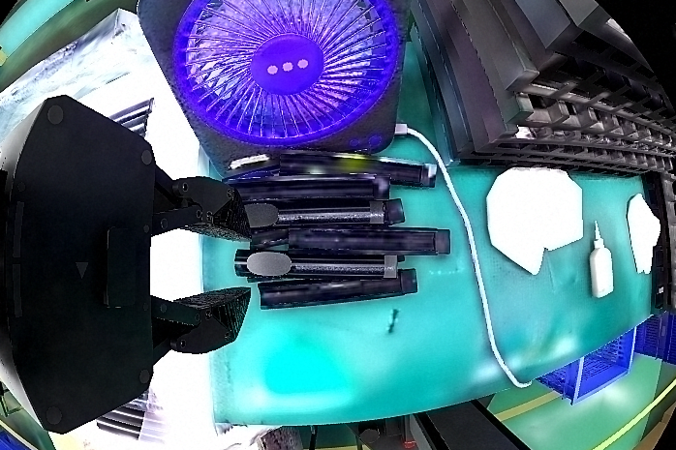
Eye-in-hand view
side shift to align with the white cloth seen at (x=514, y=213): right: 0.228 m
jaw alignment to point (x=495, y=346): right: 0.211 m, down: 0.080 m
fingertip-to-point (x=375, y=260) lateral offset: right: 0.095 m
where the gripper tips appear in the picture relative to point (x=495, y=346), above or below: above
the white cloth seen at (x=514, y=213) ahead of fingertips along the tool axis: 0.049 m
